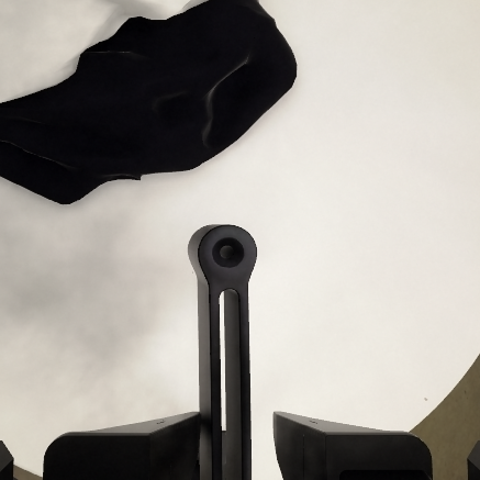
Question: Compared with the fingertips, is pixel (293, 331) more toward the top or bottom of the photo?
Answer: Top

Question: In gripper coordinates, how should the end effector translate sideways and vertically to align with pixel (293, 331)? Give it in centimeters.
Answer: 6.8 centimeters right and 2.3 centimeters down

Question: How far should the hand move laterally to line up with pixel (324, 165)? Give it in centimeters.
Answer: 10.9 centimeters right

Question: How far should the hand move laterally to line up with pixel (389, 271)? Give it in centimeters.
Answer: 19.9 centimeters right

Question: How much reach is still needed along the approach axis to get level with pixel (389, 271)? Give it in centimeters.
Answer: Roughly 30.4 centimeters

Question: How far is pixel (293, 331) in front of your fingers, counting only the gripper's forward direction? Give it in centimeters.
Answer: Roughly 26.4 centimeters

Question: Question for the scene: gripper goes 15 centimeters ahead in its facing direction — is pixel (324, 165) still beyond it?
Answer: Yep

